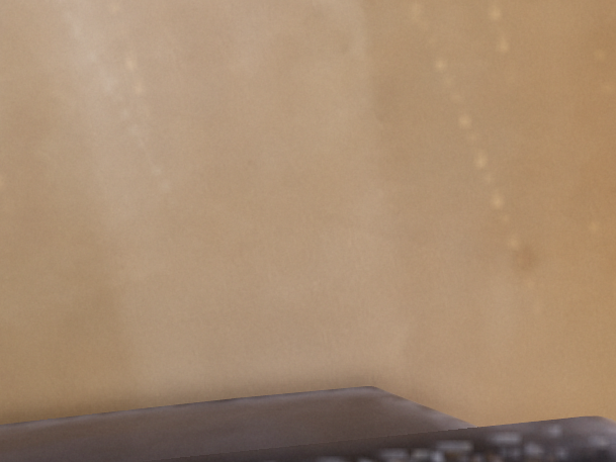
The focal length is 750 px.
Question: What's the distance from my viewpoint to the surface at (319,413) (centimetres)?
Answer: Around 11.6 cm.

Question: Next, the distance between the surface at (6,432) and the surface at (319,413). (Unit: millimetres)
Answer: Around 48 mm.

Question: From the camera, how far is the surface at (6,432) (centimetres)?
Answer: Around 10.9 cm.

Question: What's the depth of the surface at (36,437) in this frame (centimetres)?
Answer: Around 10.5 cm.

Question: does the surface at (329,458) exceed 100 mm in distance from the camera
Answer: No.

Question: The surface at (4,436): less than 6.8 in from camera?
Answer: Yes.

